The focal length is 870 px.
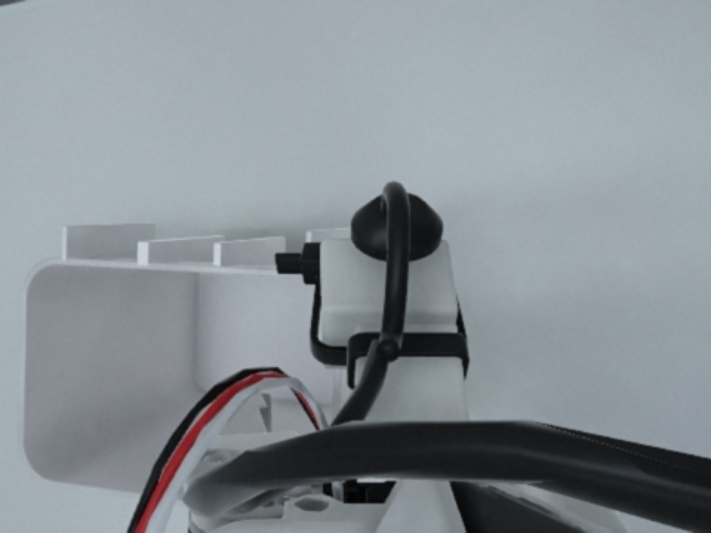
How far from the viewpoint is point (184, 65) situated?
1.076 ft

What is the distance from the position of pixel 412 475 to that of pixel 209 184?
11.31 inches

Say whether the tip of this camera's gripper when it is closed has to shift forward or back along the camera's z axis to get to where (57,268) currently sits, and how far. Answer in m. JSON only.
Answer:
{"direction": "forward", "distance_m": 0.028}

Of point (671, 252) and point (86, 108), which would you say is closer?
point (671, 252)

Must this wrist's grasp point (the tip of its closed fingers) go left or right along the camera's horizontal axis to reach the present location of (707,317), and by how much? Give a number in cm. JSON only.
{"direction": "right", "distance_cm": 11.7}

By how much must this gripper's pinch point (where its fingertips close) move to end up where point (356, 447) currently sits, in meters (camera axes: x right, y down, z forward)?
(0.004, -0.023, -0.160)

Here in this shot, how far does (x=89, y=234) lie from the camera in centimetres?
24.0

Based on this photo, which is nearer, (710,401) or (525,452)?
(525,452)

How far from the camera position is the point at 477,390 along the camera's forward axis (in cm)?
30.6

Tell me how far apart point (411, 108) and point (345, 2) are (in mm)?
45

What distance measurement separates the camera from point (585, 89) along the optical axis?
0.952 feet

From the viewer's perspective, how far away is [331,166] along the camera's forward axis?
31.5 cm

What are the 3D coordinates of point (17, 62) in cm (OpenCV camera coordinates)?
(-13.8, -8.3, 34.8)

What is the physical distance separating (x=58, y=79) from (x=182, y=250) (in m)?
0.14

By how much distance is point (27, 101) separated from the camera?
347 mm

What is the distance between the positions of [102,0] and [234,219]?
0.10 m

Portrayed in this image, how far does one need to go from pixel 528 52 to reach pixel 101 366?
174mm

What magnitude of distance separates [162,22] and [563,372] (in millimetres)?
197

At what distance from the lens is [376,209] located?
142mm

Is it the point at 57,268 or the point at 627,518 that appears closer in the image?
the point at 57,268

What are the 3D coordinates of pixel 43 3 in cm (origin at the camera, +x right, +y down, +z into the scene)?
(-12.5, -10.6, 34.3)

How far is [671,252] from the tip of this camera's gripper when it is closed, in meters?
0.14

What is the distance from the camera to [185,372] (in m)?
0.32

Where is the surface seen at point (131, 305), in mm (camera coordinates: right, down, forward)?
(-75, 13, 286)

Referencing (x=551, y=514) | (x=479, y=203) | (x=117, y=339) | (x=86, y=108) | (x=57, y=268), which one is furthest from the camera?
(x=86, y=108)

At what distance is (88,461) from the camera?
25.2 centimetres

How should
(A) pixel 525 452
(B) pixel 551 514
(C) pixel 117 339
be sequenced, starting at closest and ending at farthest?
1. (A) pixel 525 452
2. (B) pixel 551 514
3. (C) pixel 117 339
